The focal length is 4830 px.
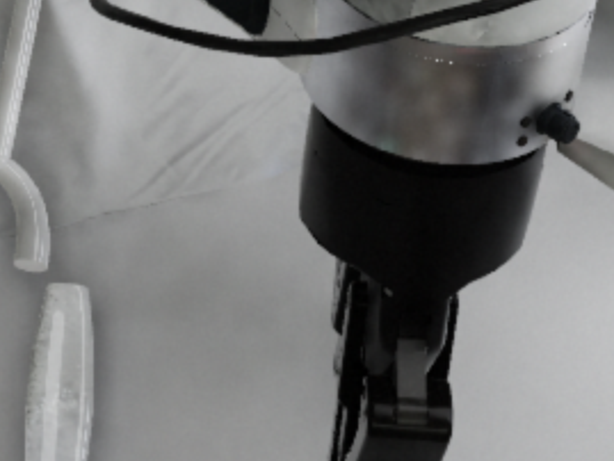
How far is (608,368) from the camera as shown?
1702 millimetres

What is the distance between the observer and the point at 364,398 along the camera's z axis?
153.0cm

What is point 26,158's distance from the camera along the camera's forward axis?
1752 mm

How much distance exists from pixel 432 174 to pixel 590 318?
0.236 metres

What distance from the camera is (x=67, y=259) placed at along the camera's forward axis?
1731 millimetres

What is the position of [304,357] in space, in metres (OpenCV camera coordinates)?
(-0.001, 0.045, 1.708)

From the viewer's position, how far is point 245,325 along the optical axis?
1715 millimetres

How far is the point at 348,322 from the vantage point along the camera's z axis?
5.087 ft

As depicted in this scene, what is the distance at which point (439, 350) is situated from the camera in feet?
5.020

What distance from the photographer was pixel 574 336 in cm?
170.8

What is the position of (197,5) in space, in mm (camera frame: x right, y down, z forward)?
(-40, -83, 1783)

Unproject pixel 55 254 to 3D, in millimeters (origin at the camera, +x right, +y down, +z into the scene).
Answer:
(-90, 9, 1732)

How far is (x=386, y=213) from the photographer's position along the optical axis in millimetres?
1500

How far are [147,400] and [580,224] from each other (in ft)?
0.555
